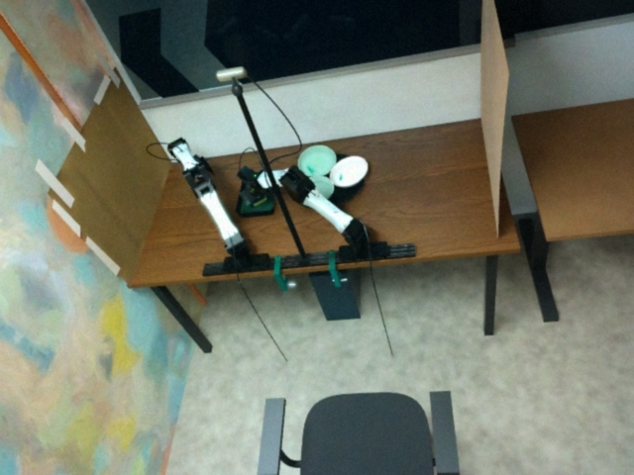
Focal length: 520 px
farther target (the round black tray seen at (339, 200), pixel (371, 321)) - pixel (371, 321)
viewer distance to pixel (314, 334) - 2.81 metres
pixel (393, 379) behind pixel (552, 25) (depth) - 0.38 metres
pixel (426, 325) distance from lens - 2.70 metres
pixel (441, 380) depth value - 2.50 metres
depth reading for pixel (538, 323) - 2.57 metres
